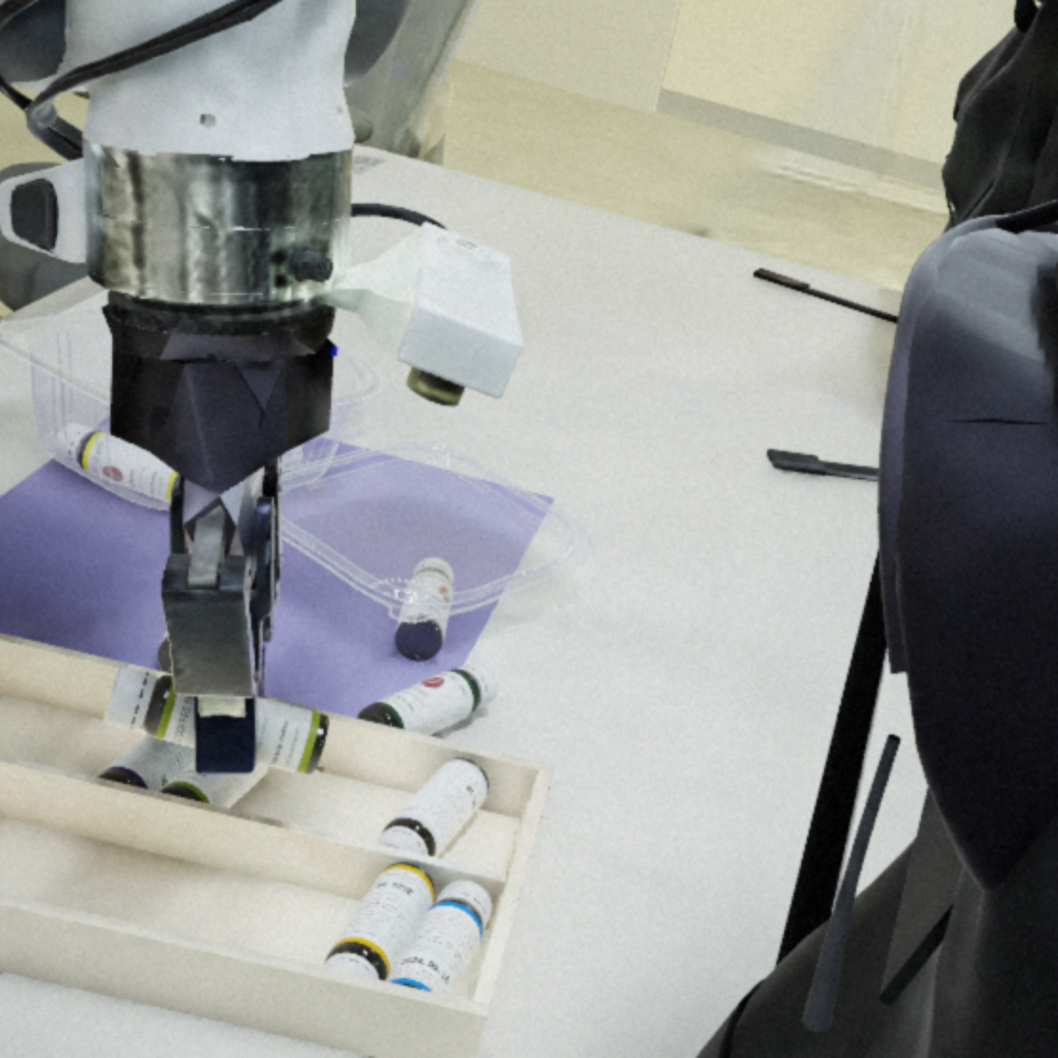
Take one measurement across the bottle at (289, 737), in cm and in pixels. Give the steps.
Physical size ≈ 2.5 cm
Endpoints: (257, 730), (323, 746)
Size in the image = sqrt((323 - 257)^2 + (746 - 730)^2) = 68 px
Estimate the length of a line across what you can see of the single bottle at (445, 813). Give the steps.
Physical size ≈ 2.3 cm
Endpoints: (418, 789), (460, 827)
Size in the image = sqrt((460 - 418)^2 + (827 - 789)^2) = 57 px
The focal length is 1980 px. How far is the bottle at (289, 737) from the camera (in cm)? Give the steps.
Distance from the camera = focal length * physical size / size in the image = 1980 * 2.5 / 68 = 72.8 cm
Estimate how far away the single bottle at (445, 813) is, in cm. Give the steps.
Distance from the camera = focal length * physical size / size in the image = 1980 * 2.3 / 57 = 79.9 cm
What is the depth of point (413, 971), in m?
0.701
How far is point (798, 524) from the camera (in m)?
1.258
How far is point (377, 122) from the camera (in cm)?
257.4
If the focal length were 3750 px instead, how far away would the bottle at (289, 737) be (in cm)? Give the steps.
Distance from the camera = focal length * physical size / size in the image = 3750 * 2.5 / 68 = 137.9 cm
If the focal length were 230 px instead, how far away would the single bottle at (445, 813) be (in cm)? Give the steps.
Distance from the camera = focal length * physical size / size in the image = 230 * 2.3 / 57 = 9.3 cm
